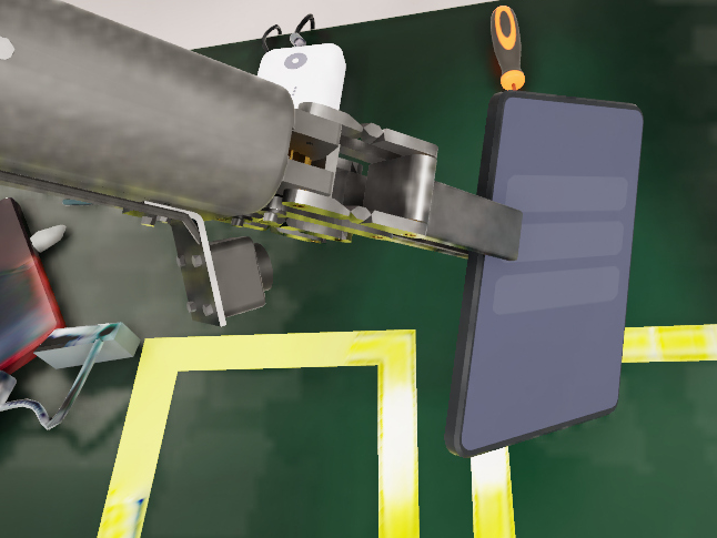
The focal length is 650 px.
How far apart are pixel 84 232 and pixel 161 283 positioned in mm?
100

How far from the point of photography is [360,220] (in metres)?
0.20

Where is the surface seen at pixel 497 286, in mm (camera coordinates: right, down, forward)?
(59, 7, 280)

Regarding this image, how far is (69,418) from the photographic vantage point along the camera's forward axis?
44.0 centimetres

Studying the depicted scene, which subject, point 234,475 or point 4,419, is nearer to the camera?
point 234,475

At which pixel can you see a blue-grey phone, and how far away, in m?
(576, 275), 0.307 m

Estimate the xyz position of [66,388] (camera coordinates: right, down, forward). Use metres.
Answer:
(-0.206, 0.084, 0.453)

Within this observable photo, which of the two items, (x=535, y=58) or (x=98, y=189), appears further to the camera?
(x=535, y=58)

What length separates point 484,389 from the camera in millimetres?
276

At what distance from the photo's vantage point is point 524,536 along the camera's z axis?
0.35m

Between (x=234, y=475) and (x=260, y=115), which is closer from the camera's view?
(x=260, y=115)

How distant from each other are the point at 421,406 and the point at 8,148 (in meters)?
0.30

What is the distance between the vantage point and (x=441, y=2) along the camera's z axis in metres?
1.77

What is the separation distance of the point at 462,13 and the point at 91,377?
0.44 m

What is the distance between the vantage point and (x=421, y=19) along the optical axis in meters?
0.59

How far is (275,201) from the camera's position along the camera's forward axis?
0.21 m

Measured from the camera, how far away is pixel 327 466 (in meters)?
0.39

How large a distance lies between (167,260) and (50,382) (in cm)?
12.0
